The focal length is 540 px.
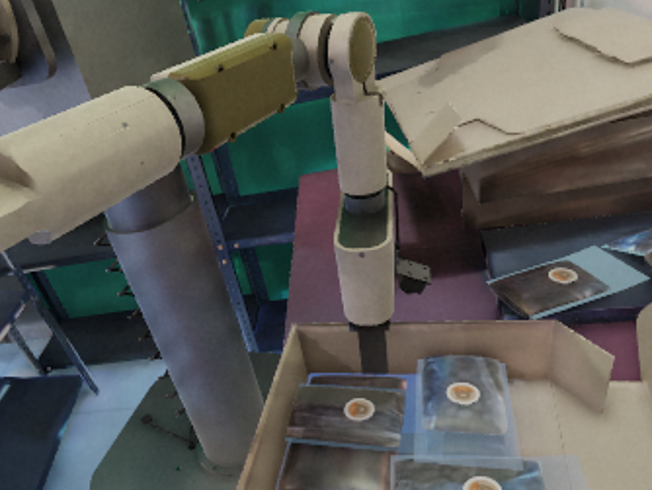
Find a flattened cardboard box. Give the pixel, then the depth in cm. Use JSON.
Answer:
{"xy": [528, 92], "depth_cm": 88.9}

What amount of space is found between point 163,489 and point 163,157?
971 millimetres

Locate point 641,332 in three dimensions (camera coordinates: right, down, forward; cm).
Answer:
(36.5, 11.2, 67.9)

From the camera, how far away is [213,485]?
3.419 feet

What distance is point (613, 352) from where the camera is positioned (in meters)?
0.693

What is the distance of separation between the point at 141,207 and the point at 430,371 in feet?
1.524

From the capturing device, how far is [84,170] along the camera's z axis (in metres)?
0.255

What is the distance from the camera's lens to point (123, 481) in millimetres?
1077

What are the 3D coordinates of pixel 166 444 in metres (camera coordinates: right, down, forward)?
(-0.370, 0.462, 1.154)

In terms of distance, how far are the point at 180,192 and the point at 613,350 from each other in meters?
0.623

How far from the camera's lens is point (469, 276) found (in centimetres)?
87.5

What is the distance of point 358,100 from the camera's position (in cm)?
44.6

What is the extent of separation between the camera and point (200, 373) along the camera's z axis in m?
0.931

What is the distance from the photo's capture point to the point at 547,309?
28.23 inches

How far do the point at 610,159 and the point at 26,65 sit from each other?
0.764m
